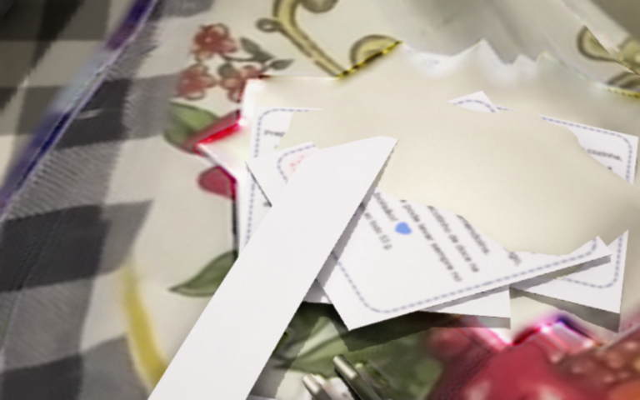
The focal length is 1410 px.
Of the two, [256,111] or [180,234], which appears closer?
[180,234]

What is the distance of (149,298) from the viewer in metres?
0.31

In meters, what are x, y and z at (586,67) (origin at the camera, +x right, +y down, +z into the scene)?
(0.065, -0.032, 0.345)

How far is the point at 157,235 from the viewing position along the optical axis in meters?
0.32

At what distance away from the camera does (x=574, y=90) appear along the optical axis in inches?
13.59

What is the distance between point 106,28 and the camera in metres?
0.36

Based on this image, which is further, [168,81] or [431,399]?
[168,81]

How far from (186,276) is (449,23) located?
0.333ft

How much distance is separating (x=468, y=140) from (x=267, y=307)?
2.69 inches

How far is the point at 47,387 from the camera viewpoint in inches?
11.39

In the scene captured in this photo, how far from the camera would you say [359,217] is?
32.1 cm

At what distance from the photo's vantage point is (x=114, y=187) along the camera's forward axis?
0.32m

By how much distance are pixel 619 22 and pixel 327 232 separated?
0.339 ft

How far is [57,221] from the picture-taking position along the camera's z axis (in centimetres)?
31.5

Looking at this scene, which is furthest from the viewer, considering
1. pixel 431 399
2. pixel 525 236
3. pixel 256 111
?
pixel 256 111

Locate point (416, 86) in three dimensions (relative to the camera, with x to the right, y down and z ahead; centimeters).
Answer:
(2.4, -2.9, 35.6)

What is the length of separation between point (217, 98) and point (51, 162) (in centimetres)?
4.6
